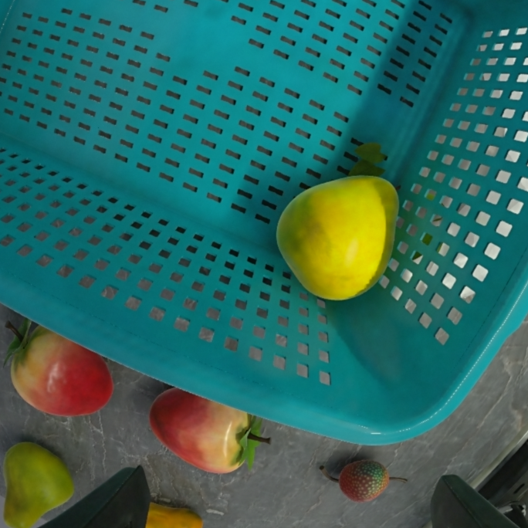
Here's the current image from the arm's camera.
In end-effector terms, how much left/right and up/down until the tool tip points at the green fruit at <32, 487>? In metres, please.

0.220 metres left / 0.167 metres down

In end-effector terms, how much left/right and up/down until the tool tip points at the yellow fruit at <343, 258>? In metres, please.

0.022 metres right / 0.036 metres up

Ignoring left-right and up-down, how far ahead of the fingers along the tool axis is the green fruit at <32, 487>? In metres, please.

around 0.095 metres

